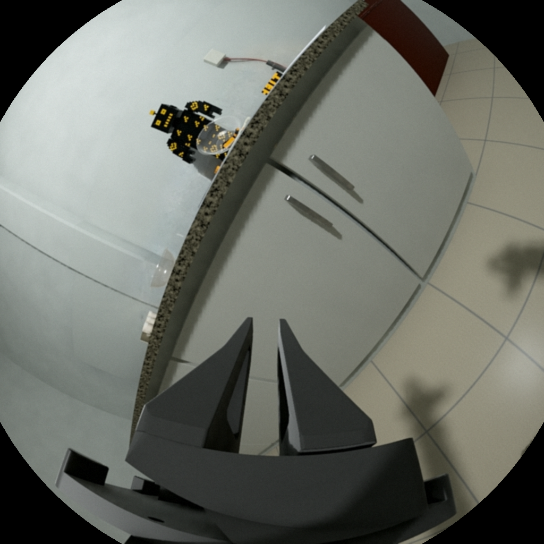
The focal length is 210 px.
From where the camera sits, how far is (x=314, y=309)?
1.825ft

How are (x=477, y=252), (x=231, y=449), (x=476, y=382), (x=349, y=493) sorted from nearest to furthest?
(x=349, y=493), (x=231, y=449), (x=476, y=382), (x=477, y=252)

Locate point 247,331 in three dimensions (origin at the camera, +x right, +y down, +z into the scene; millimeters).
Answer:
(-11, 26, 92)

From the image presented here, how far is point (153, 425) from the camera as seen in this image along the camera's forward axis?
36 mm

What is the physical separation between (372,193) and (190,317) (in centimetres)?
53.1

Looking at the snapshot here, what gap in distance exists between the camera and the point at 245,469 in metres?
0.031

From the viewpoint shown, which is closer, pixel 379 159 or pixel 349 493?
pixel 349 493

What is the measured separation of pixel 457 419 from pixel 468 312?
1.189ft

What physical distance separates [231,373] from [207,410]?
0.69 inches

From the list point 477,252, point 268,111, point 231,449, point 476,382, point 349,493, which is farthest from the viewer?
point 477,252

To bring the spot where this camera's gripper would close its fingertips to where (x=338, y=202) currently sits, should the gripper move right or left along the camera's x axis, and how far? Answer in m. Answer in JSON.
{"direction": "right", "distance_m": 0.152}

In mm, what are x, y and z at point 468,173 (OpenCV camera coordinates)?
(772, -384, 521)

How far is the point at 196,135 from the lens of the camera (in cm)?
69.5

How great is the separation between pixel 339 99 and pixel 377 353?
89.1 centimetres

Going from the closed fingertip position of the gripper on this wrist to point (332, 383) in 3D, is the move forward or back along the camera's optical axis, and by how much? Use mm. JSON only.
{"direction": "back", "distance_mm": 57}

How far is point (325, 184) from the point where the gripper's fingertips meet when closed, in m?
0.398

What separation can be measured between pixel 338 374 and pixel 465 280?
0.599 metres

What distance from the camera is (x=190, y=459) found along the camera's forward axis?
31 mm

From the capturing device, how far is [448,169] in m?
0.488

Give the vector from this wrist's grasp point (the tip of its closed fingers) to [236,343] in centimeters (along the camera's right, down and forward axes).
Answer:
(-1.1, -0.1, -3.4)

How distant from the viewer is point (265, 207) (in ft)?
1.365

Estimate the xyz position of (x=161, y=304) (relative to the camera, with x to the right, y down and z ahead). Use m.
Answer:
(-0.235, 0.070, 0.412)

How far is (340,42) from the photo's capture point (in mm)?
288

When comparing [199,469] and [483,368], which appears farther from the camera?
[483,368]

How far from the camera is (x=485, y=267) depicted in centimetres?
48.4

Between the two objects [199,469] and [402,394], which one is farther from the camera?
[402,394]

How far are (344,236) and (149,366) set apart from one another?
60.5cm
